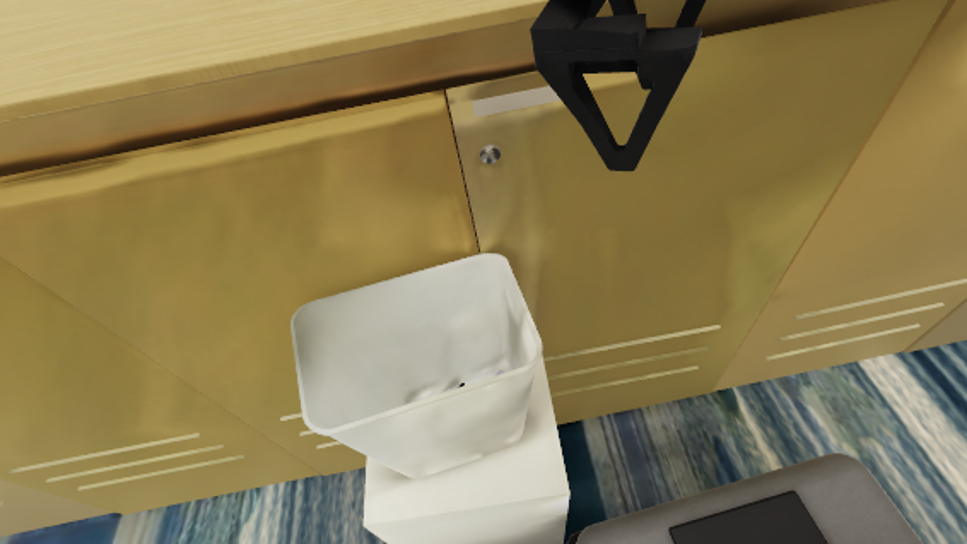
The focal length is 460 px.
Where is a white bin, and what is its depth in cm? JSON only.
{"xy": [385, 349], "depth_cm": 54.6}
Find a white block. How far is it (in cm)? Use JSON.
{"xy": [533, 505], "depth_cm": 54.7}
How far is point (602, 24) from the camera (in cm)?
19.1
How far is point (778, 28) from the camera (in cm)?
36.6
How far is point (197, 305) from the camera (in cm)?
49.5
